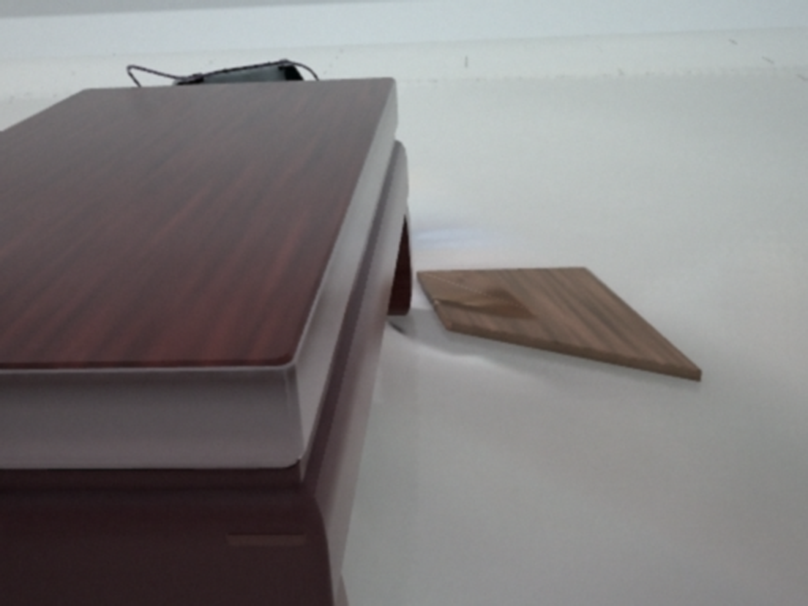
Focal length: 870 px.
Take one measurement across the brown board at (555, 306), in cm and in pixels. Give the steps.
Real size ≈ 53.8 cm
Edge pixels: (416, 278), (653, 326)
Size in the image = √((653 - 416)² + (326 - 278)²) = 242 px
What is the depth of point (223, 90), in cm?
166.5
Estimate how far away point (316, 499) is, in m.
0.72
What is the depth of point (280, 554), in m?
0.72
